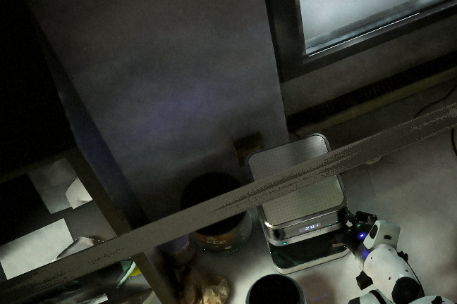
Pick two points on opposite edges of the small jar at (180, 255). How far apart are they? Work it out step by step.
Real size ~ 8.5 cm
Edges: (165, 262), (196, 248)
Apparent size = sqrt((196 - 165)**2 + (262 - 248)**2) = 34 px
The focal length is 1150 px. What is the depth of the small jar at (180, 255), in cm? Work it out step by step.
Depth = focal length * real size / apparent size = 1150 * 8.5 / 34 = 287.5 cm
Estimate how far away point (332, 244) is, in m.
2.779
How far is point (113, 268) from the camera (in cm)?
267.2
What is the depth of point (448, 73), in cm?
312.2
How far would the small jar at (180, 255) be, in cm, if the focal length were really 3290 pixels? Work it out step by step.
Depth = focal length * real size / apparent size = 3290 * 8.5 / 34 = 822.5 cm
